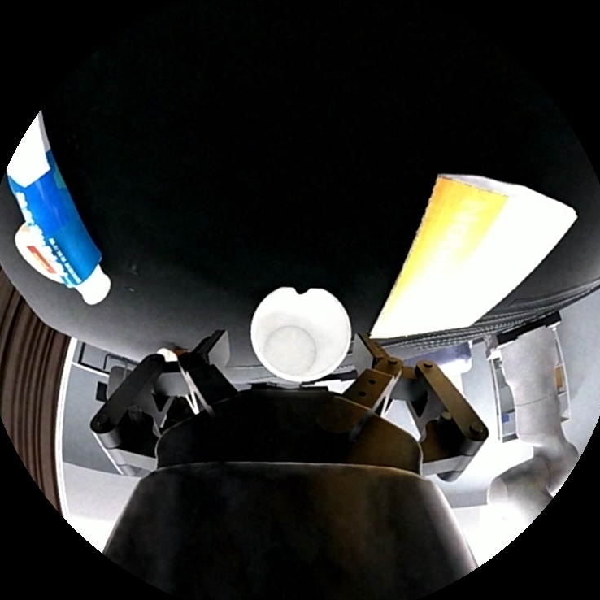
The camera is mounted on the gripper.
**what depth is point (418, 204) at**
~96 millimeters

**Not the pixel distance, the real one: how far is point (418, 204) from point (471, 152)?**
~41 millimeters

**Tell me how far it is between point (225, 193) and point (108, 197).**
~73 millimeters

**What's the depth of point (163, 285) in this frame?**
~166 millimeters

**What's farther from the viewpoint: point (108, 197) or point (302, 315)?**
point (302, 315)

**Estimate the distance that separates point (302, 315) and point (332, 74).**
~185 millimeters

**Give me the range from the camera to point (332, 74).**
~46 millimeters

